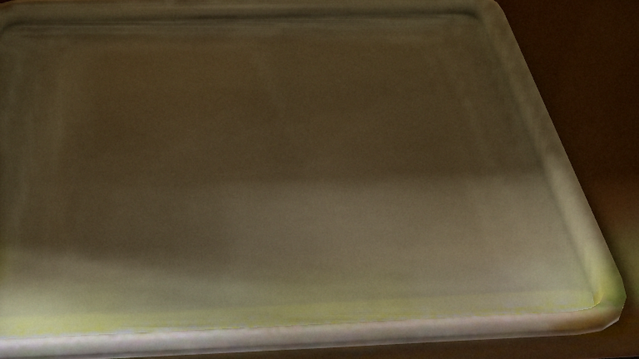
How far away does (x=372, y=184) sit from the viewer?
0.221m

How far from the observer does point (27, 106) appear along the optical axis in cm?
24.1

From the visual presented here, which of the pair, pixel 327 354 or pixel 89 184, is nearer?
pixel 327 354

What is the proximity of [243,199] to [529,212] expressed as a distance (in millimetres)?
61

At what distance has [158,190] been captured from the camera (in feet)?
0.715

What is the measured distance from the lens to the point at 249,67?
25.6 cm

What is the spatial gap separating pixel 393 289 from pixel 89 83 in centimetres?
9.9

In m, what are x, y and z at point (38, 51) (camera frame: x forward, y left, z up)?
(0.259, 0.072, 0.033)

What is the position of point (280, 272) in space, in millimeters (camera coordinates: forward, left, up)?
(200, 8, -18)

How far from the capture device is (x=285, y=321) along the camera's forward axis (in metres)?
0.189

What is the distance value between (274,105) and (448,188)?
0.049m

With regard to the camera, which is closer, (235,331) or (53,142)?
(235,331)

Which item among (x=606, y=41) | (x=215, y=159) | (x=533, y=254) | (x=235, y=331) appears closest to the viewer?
(x=235, y=331)

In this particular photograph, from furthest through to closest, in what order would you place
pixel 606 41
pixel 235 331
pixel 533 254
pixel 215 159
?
pixel 606 41, pixel 215 159, pixel 533 254, pixel 235 331

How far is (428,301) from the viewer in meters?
0.194

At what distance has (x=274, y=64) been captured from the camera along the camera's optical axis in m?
0.257

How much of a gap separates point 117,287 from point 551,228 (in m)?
0.089

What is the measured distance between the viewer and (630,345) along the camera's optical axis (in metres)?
0.199

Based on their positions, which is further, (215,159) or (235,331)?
(215,159)

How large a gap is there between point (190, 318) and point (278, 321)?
0.016m

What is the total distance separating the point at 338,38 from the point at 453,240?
3.20 inches

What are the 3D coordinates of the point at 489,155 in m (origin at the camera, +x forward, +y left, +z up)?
(0.230, -0.039, 0.005)

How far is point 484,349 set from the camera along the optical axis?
0.641 ft
